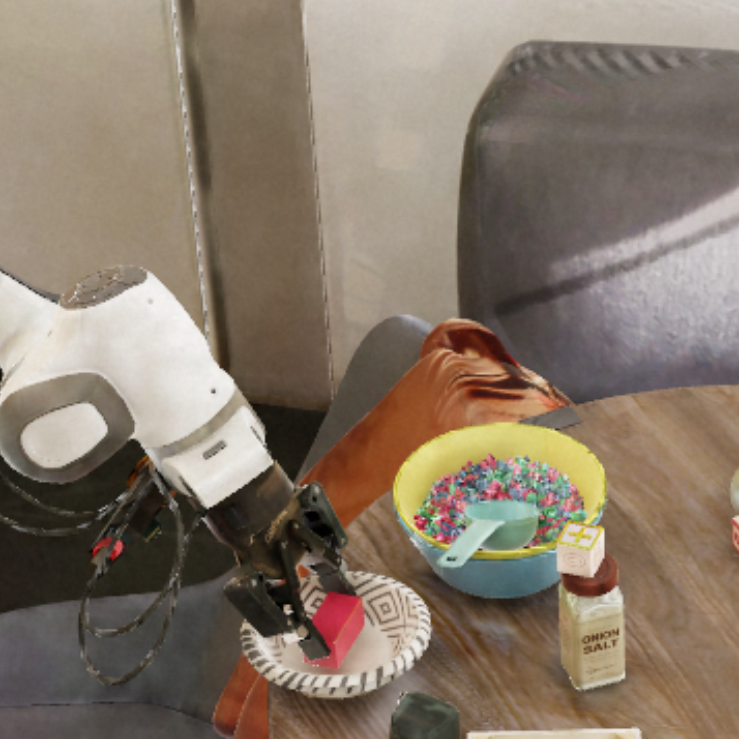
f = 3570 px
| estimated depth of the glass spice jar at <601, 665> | 9.3 ft |
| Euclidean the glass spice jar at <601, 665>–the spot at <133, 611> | 3.9 ft |
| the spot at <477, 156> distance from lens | 13.6 ft |
